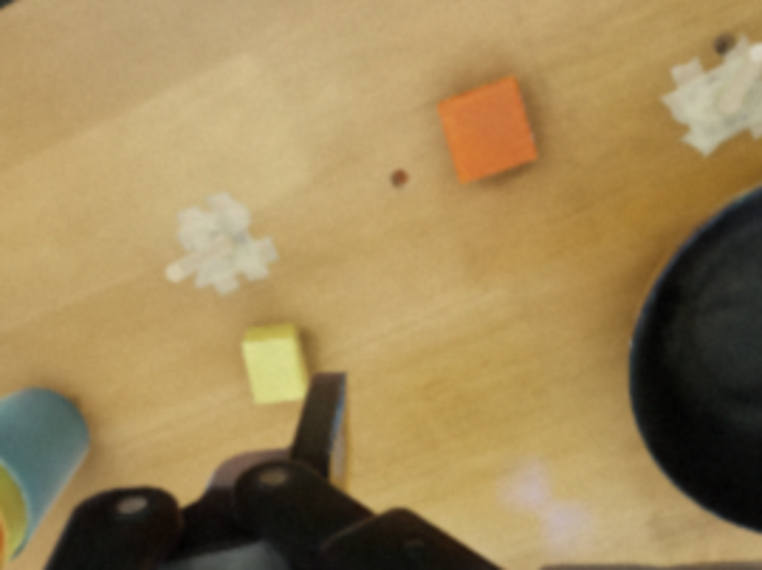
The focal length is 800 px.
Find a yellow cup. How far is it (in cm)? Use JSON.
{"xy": [1, 498], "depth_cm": 37.1}
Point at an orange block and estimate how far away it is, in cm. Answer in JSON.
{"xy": [475, 142], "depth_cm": 35.7}
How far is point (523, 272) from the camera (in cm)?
40.4
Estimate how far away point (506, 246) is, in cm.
40.0
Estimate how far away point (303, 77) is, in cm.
38.3
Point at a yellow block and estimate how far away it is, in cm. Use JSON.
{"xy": [266, 345], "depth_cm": 40.5}
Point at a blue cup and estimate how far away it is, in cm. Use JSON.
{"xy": [46, 458], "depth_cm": 41.2}
